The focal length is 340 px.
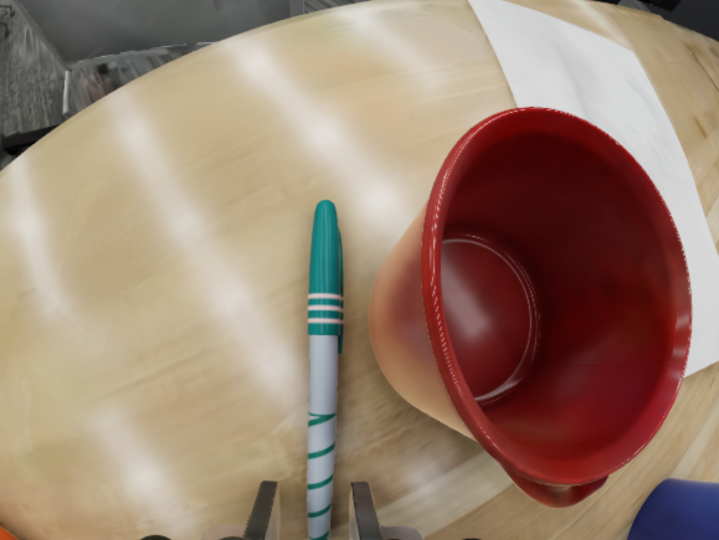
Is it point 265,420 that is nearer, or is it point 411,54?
point 265,420

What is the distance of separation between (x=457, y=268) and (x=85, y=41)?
1.67m

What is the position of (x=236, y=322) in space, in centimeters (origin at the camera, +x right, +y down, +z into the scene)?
(-4.8, 2.1, 12.5)

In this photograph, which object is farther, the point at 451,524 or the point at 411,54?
the point at 411,54

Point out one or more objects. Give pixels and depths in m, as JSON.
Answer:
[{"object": "red mug", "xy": [503, 353], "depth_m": 0.131}, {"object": "green striped marker", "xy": [321, 423], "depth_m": 0.111}]

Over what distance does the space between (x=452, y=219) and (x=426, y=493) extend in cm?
11.4

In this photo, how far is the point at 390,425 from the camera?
0.12 metres

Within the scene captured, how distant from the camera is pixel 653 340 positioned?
0.234ft

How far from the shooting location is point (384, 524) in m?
0.11

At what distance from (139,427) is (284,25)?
0.23m

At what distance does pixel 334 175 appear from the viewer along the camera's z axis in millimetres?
143

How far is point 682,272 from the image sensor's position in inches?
2.58

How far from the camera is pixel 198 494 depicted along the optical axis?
4.19 inches

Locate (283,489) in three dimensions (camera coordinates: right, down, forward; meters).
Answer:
(-0.028, 0.088, 0.112)

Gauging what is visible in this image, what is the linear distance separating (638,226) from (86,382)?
21.7 cm

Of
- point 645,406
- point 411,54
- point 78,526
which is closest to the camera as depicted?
point 645,406

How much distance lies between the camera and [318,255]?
0.12 metres

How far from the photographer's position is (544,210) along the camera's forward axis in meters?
0.11
